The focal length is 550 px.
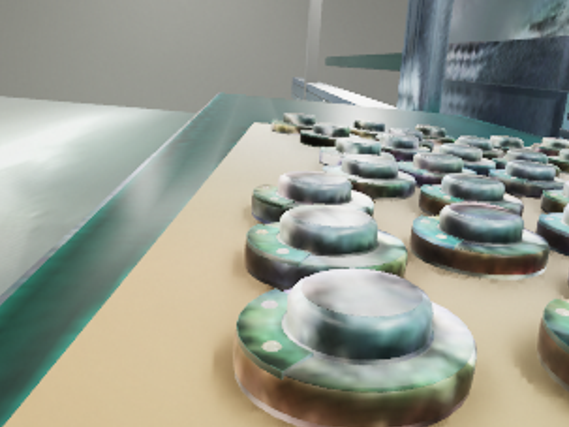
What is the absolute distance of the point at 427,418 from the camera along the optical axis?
2.45 inches

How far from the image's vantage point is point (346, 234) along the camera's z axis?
0.341 ft

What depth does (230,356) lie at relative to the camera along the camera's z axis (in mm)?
80

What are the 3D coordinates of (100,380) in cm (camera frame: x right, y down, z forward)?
(-2.2, 2.1, 7.4)

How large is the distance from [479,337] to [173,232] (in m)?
0.076

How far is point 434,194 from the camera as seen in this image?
0.162 metres

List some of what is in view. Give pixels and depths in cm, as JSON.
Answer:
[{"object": "round stepped disc", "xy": [365, 341], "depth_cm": 6.5}]

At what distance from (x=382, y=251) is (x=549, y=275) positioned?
0.136 ft

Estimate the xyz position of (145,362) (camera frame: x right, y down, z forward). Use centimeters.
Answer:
(-1.8, 2.0, 7.8)

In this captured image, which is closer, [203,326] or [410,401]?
[410,401]

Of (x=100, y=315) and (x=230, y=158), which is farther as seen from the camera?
(x=230, y=158)

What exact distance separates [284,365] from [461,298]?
0.050 meters

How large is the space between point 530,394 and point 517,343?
0.015m

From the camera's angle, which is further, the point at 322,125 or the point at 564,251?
the point at 322,125

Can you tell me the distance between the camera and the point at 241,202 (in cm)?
16.6

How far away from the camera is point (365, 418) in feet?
0.199

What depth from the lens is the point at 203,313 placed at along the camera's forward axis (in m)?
0.093

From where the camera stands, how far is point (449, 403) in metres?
0.064
